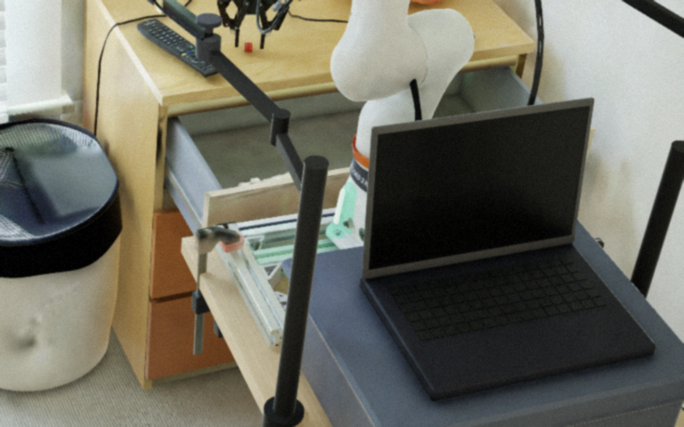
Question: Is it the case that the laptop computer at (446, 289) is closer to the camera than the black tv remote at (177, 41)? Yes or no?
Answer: Yes.

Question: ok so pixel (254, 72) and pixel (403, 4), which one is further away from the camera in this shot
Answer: pixel (254, 72)

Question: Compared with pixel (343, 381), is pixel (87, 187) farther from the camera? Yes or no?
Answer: Yes.

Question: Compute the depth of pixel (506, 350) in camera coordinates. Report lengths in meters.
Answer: 2.04

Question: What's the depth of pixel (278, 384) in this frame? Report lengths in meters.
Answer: 2.15

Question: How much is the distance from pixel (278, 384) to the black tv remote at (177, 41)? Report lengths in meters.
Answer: 0.94

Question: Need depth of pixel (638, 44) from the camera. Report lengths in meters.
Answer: 2.86

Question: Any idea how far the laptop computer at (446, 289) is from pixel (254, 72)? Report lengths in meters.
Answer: 0.86

